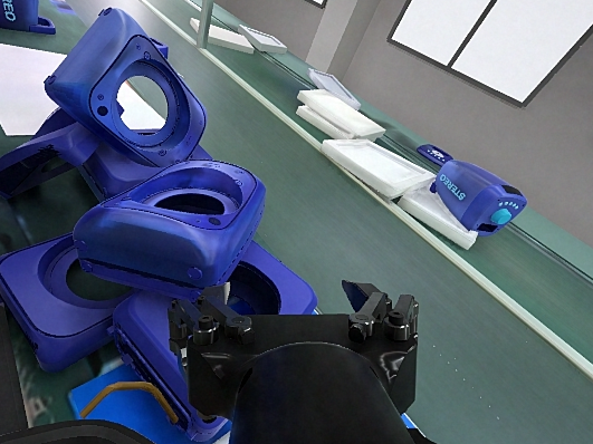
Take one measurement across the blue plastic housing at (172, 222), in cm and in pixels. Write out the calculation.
True size ≈ 17.6 cm
Edges: (99, 204), (250, 242)
Size in pixels = √((250 - 99)² + (242 - 204)²) = 156 px
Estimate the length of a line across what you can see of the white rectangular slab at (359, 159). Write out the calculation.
True size ≈ 37.0 cm
Edges: (323, 141), (417, 189)
Size in pixels = √((417 - 323)² + (189 - 141)²) = 106 px
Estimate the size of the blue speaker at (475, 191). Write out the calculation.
True size ≈ 27.6 cm
Edges: (446, 162), (507, 224)
Size in pixels = √((507 - 446)² + (224 - 162)²) = 87 px
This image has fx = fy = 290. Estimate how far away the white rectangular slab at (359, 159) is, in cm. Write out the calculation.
Distance from the camera = focal length · true size / size in pixels = 290 · 37.0 / 106 = 101.2 cm
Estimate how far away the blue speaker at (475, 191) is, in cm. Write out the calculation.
Distance from the camera = focal length · true size / size in pixels = 290 · 27.6 / 87 = 92.0 cm
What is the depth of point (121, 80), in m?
0.443
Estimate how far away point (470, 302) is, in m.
0.715
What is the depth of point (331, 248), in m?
0.682
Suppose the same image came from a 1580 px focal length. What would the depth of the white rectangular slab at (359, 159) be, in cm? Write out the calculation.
Distance from the camera = focal length · true size / size in pixels = 1580 · 37.0 / 106 = 551.5 cm
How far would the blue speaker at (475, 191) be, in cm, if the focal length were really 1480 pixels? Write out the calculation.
Distance from the camera = focal length · true size / size in pixels = 1480 · 27.6 / 87 = 469.5 cm
